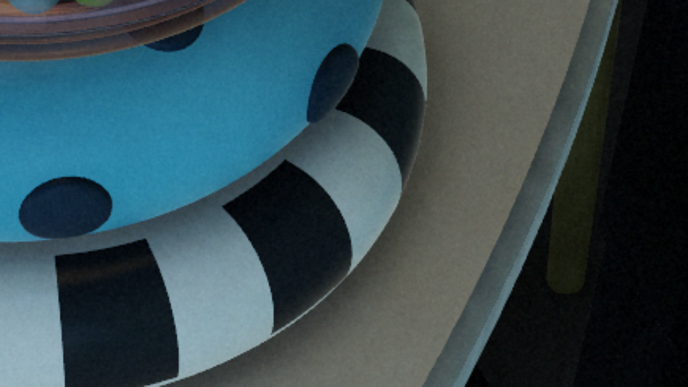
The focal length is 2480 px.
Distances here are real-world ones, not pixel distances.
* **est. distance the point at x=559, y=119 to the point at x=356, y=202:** 5 cm
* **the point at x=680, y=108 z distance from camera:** 108 cm
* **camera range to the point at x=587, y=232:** 163 cm
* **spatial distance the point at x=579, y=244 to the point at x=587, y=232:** 1 cm
